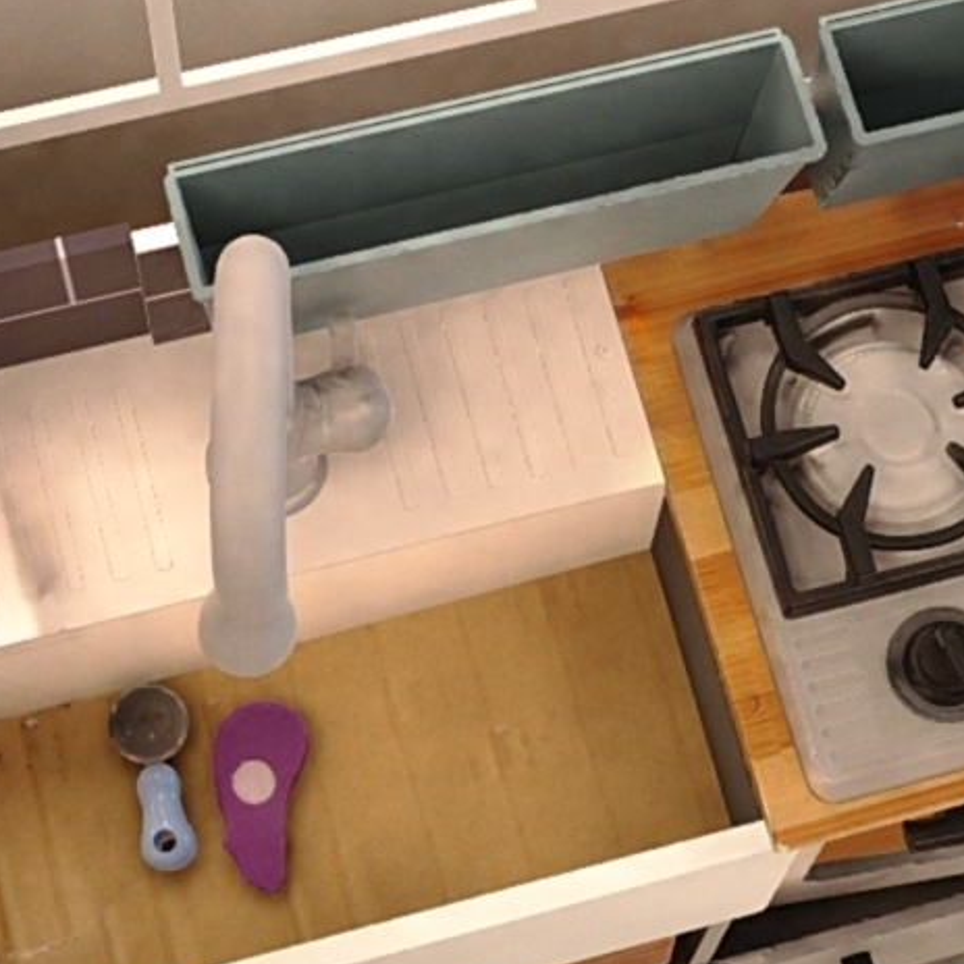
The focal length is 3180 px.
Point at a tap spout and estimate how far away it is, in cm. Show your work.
Location: (256, 640)
Endpoints: (247, 237), (247, 677)
Size in pixels = 677 − 237 = 440 px
Physical size ≈ 15.9 cm
Distance from the camera = focal length × physical size / size in pixels = 3180 × 15.9 / 440 = 114.9 cm
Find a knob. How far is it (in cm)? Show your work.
Location: (931, 665)
Endpoints: (946, 621), (946, 706)
Size in pixels = 706 − 621 = 85 px
Physical size ≈ 3.5 cm
Distance from the camera = focal length × physical size / size in pixels = 3180 × 3.5 / 85 = 130.9 cm
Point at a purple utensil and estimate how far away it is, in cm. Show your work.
Location: (277, 740)
Endpoints: (239, 868), (270, 702)
Size in pixels = √((270 − 239)² + (868 − 702)²) = 169 px
Physical size ≈ 7.4 cm
Distance from the camera = focal length × physical size / size in pixels = 3180 × 7.4 / 169 = 139.2 cm
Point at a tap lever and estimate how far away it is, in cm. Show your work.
Location: (362, 431)
Endpoints: (316, 390), (380, 376)
Size in pixels = √((380 − 316)² + (390 − 376)²) = 66 px
Physical size ≈ 2.7 cm
Distance from the camera = focal length × physical size / size in pixels = 3180 × 2.7 / 66 = 130.1 cm
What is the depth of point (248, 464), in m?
1.069
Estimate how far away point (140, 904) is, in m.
1.359
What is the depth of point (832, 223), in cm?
138.5
